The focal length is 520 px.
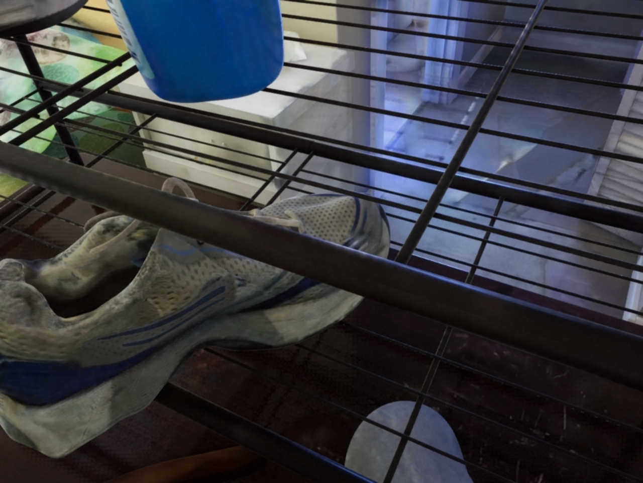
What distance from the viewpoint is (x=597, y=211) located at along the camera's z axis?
0.42 m

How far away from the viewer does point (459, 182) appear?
46.6 cm

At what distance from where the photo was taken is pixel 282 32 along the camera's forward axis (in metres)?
0.26

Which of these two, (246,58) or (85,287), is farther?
(85,287)

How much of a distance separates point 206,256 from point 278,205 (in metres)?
0.10

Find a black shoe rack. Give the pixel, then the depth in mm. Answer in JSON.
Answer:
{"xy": [397, 291], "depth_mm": 153}

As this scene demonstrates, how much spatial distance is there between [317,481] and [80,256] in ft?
0.61

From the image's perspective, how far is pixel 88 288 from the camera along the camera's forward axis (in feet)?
1.04

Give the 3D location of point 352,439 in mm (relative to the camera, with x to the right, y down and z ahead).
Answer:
(25, 158, 414)

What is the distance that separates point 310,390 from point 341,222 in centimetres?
20.6

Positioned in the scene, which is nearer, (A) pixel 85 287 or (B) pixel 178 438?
(A) pixel 85 287

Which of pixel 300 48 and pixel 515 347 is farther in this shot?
pixel 300 48

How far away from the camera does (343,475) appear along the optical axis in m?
0.28

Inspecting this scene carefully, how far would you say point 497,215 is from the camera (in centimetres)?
43.5

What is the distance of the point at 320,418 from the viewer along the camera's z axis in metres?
0.47

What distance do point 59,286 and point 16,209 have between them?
0.46 meters

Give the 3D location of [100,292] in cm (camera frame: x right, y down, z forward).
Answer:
(-14.0, 3.2, 32.9)

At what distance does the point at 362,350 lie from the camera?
517 millimetres
